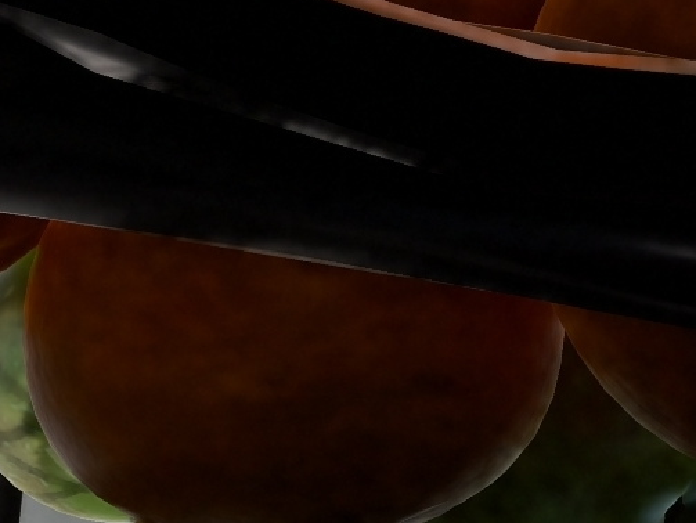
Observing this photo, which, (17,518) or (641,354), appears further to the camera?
(17,518)

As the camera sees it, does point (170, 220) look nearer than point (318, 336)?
Yes

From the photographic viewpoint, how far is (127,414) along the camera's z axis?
0.065 metres

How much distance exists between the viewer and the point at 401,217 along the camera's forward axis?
0.020 meters

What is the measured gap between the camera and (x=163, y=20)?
0.020 m

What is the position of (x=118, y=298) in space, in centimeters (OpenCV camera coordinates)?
(-1.7, 0.3, 6.5)

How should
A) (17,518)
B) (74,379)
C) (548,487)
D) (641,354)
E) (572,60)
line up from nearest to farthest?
(572,60)
(641,354)
(74,379)
(548,487)
(17,518)

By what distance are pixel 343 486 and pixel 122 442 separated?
0.67 inches

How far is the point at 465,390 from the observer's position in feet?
0.212

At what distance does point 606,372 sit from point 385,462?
1.9 cm

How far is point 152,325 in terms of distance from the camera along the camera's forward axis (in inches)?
2.48

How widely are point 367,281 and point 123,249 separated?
0.019 metres

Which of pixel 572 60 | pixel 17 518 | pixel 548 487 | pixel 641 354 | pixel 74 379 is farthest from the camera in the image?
pixel 17 518

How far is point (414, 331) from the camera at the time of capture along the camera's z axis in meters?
0.062

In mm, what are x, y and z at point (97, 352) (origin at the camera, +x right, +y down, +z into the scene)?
(-19, 7, 65)

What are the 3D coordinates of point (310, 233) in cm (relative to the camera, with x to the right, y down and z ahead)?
(-0.1, -0.1, 2.1)

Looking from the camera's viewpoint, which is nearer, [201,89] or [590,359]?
[201,89]

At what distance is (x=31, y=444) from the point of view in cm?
17.2

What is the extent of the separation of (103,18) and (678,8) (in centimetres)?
3.2

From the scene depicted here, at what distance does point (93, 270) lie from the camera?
2.63 inches

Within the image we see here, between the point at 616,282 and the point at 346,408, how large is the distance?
0.142 feet

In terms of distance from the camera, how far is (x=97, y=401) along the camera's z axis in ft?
0.216
